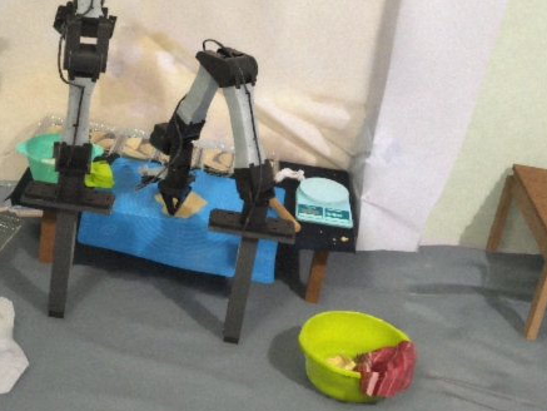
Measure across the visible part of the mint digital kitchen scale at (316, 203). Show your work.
Physical size ≈ 16.1 cm
Edge pixels: (295, 202), (349, 202)
Size in pixels = 349 − 295 = 54 px
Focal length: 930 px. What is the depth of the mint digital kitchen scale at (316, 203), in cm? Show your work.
Distance from the camera = focal length × physical size / size in pixels = 930 × 16.1 / 54 = 277.3 cm
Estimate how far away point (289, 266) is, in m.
2.762
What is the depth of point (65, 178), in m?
2.150
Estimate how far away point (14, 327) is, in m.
2.236
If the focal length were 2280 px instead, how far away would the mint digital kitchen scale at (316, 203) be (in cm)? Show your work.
Distance from the camera = focal length × physical size / size in pixels = 2280 × 16.1 / 54 = 679.8 cm
